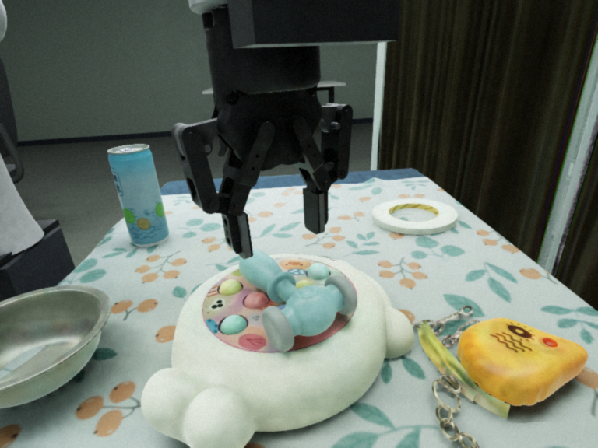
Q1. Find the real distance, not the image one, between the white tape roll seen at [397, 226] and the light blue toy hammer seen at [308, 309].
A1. 31.4 centimeters

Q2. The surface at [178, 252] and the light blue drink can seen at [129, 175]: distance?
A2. 12.6 centimeters

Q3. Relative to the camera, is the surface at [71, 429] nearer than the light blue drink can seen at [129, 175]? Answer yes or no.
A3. yes

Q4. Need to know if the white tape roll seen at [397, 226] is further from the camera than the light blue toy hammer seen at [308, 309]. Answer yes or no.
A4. yes

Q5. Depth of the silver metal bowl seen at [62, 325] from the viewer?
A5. 35.8 centimeters

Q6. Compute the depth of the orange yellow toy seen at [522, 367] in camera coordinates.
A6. 25.5 centimeters

